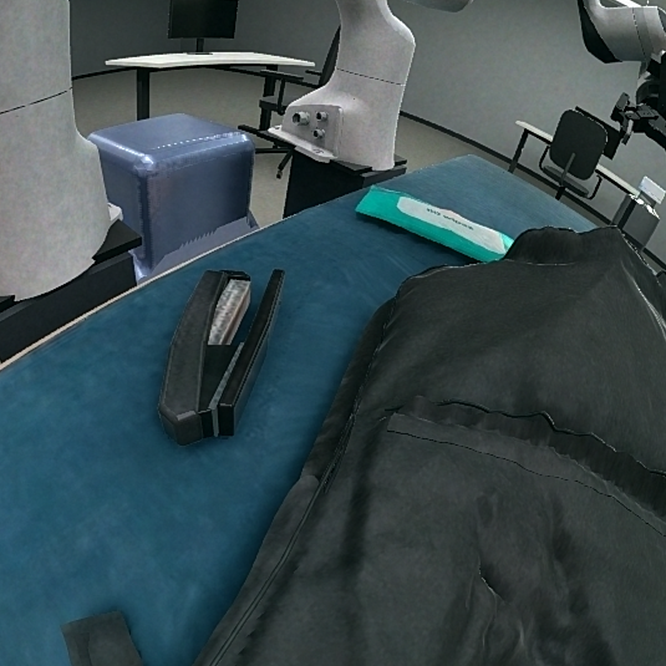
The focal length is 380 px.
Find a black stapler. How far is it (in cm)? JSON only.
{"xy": [201, 411], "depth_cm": 17.6}
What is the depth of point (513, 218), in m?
0.507
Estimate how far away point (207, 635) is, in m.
0.129
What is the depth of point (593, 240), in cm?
17.5
